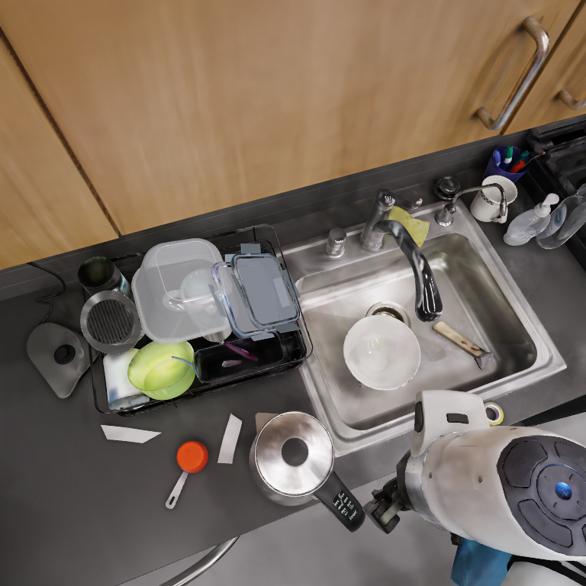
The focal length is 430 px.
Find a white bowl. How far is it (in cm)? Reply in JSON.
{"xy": [391, 351], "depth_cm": 104.1}
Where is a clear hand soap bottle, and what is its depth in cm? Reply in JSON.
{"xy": [529, 225], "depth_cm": 97.6}
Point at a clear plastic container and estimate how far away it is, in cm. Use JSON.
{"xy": [173, 291], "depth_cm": 69.4}
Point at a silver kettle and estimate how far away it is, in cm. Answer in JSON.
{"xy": [301, 469], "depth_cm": 60.9}
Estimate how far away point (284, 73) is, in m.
0.338
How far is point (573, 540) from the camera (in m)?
0.251
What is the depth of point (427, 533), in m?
1.543
